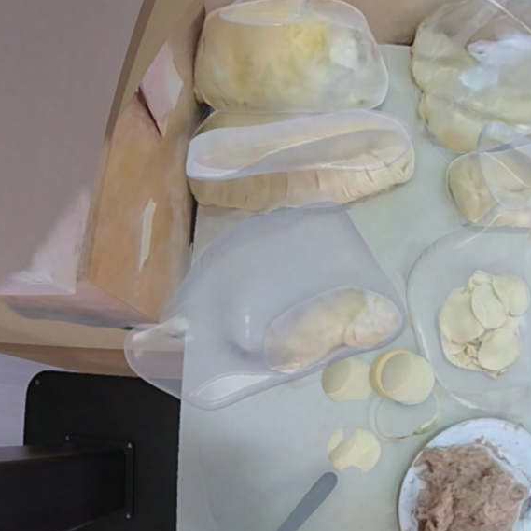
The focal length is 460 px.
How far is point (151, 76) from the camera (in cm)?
46.9
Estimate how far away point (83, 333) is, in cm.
65.4
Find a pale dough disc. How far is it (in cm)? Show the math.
Pixel: (341, 377)
Opposite edges: (321, 384), (368, 376)
Size in the image = sqrt((368 - 321)**2 + (384 - 376)**2) = 48 px
Physical size ~ 6.4 cm
Depth = focal length * physical size / size in the image = 460 * 6.4 / 48 = 61.3 cm
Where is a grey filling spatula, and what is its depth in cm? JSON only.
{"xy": [320, 490], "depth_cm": 54.5}
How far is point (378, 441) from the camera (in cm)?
58.4
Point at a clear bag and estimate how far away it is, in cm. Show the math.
Pixel: (290, 310)
Opposite edges: (125, 355), (376, 260)
Size in the image = sqrt((376 - 125)**2 + (355 - 260)**2) = 268 px
Physical size ~ 33.2 cm
Depth = focal length * physical size / size in the image = 460 * 33.2 / 268 = 57.0 cm
